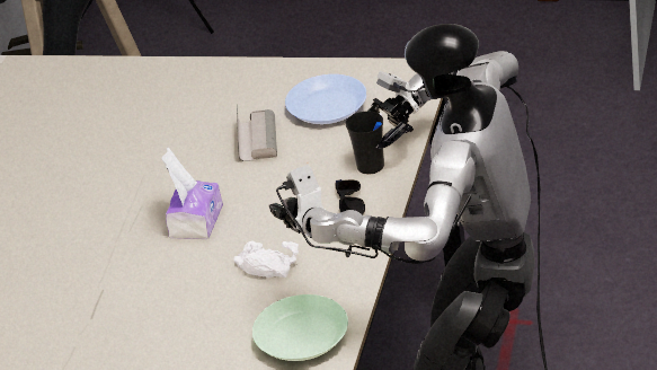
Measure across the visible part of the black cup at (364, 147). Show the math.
True size ~ 13.3 cm
Edge pixels: (363, 111), (365, 173)
Size in pixels = sqrt((365 - 363)**2 + (173 - 111)**2) = 62 px
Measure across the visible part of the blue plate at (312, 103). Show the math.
True size ~ 18.3 cm
Edge pixels: (285, 99), (364, 99)
Size in pixels = 364 - 285 = 79 px
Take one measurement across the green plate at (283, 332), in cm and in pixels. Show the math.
True size ~ 18.6 cm
Edge pixels: (252, 327), (346, 327)
Size in pixels = 346 - 252 = 94 px
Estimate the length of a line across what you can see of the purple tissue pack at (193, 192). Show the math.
True size ~ 9.7 cm
Edge pixels: (173, 193), (219, 191)
Size in pixels = sqrt((219 - 173)**2 + (193 - 191)**2) = 46 px
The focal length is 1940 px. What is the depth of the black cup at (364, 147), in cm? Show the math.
Distance from the camera = focal length * true size / size in pixels = 1940 * 13.3 / 62 = 416.2 cm
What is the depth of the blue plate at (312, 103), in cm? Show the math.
Distance from the camera = focal length * true size / size in pixels = 1940 * 18.3 / 79 = 449.4 cm
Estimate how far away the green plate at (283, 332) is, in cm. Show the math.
Distance from the camera = focal length * true size / size in pixels = 1940 * 18.6 / 94 = 383.9 cm
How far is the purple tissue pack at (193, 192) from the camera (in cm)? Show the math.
Distance from the camera = focal length * true size / size in pixels = 1940 * 9.7 / 46 = 409.1 cm
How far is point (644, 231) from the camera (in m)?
5.145
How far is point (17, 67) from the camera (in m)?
4.733
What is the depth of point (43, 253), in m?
4.091
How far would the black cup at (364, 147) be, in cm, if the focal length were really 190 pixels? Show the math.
Distance from the camera = focal length * true size / size in pixels = 190 * 13.3 / 62 = 40.8 cm
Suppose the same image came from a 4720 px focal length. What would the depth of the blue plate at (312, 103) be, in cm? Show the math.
Distance from the camera = focal length * true size / size in pixels = 4720 * 18.3 / 79 = 1093.4 cm
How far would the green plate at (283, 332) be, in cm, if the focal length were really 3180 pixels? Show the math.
Distance from the camera = focal length * true size / size in pixels = 3180 * 18.6 / 94 = 629.2 cm
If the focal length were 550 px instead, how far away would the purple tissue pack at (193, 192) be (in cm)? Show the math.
Distance from the camera = focal length * true size / size in pixels = 550 * 9.7 / 46 = 116.0 cm
